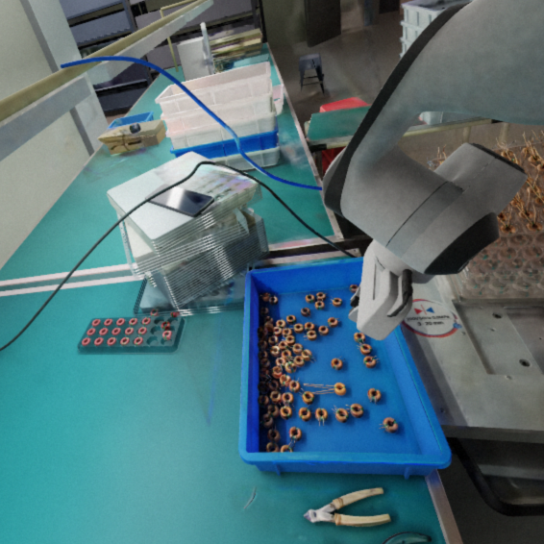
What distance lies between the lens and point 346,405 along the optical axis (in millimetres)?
700

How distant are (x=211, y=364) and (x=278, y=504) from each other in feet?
0.940

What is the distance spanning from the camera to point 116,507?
60.6 centimetres

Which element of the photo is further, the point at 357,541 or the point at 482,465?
the point at 482,465

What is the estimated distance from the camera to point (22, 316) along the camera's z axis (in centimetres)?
98.5

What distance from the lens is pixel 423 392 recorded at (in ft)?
2.101

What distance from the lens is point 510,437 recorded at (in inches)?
27.93

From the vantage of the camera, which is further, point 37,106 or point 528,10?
point 37,106

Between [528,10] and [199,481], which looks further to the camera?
[199,481]

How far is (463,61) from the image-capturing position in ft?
0.821

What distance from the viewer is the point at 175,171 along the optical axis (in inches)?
39.69

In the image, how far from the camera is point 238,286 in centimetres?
94.1

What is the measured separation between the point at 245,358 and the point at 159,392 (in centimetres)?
21.4

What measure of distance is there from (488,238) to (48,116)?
699 mm

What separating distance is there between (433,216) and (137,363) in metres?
0.690

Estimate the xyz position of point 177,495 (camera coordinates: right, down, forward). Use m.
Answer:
(-0.169, 0.365, 0.619)

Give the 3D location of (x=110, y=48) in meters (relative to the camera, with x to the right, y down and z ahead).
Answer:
(-0.462, -0.632, 0.892)

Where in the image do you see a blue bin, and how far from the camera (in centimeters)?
(418, 437), 66.1 centimeters
